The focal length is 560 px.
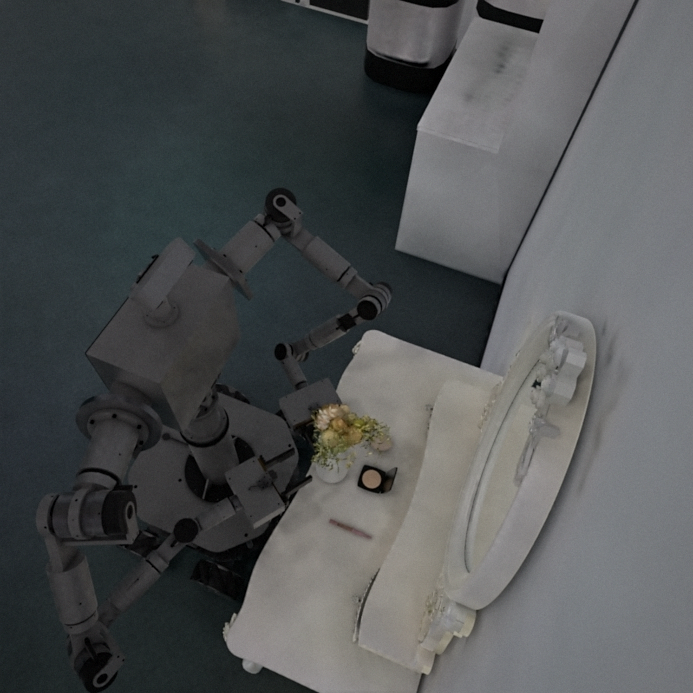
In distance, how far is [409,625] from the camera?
4.167ft

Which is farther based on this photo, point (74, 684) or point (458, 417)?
point (74, 684)

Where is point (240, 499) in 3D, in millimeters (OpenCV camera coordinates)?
(-246, 356, 1297)

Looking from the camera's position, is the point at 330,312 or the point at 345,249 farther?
the point at 345,249

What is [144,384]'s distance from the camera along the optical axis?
111.5 centimetres

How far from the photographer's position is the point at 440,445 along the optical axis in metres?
1.507

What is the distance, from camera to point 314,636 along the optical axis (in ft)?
4.364

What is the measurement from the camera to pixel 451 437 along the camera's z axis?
59.85 inches

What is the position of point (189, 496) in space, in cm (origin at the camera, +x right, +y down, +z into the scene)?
(-54.0, 51.5, 191.3)

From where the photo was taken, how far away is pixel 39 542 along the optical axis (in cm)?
211.0

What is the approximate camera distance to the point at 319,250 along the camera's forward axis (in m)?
1.416

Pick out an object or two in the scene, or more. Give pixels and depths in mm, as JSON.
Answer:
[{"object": "black makeup compact", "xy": [372, 481], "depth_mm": 1525}, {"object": "oval mirror", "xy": [548, 370], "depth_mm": 800}]

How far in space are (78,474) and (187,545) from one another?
106.4 centimetres

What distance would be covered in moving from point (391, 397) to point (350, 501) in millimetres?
341

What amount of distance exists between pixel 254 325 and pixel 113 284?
29.21 inches

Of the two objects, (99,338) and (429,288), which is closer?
(99,338)

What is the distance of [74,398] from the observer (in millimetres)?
2427

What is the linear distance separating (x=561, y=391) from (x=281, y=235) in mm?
883
